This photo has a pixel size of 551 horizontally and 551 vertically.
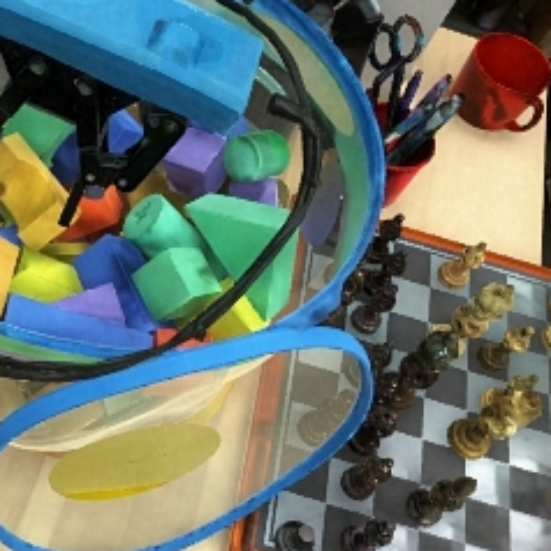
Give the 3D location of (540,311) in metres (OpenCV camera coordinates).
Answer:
(0.257, 0.035, 0.815)

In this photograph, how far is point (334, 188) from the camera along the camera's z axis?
1.762ft

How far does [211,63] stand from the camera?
0.293 m

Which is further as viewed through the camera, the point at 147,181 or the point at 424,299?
the point at 424,299

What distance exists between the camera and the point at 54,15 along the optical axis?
0.272 metres

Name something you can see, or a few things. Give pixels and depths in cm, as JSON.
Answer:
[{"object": "tan queen", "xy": [471, 434], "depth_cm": 70.0}, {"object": "red mug", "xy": [498, 68], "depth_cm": 96.8}]

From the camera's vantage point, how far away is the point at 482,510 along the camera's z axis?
2.267 feet

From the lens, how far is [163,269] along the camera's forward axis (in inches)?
19.50

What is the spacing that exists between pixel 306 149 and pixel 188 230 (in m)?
0.214

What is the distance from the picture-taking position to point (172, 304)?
1.622ft

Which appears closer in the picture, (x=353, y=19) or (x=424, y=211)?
(x=353, y=19)

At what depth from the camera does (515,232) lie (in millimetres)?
885

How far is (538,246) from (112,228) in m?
0.502

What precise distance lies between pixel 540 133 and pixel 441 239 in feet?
0.807

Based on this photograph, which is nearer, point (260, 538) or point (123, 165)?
point (123, 165)

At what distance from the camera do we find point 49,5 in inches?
10.74

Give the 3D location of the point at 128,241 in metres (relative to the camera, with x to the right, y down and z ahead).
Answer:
(-0.104, -0.024, 0.533)

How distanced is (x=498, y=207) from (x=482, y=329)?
0.235 meters
